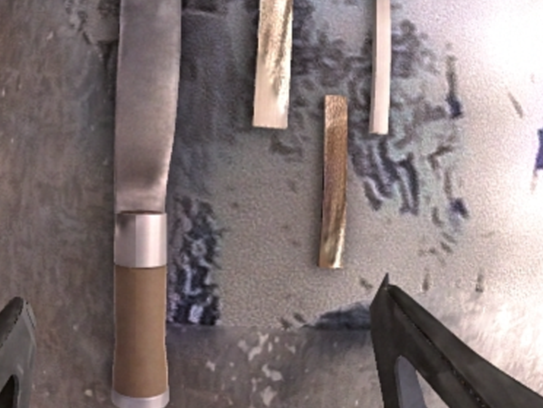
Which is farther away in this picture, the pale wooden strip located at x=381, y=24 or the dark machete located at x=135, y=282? pale wooden strip
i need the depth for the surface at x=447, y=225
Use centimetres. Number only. 30.8
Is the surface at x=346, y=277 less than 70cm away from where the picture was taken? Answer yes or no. yes
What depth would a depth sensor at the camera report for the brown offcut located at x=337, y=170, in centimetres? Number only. 28.0
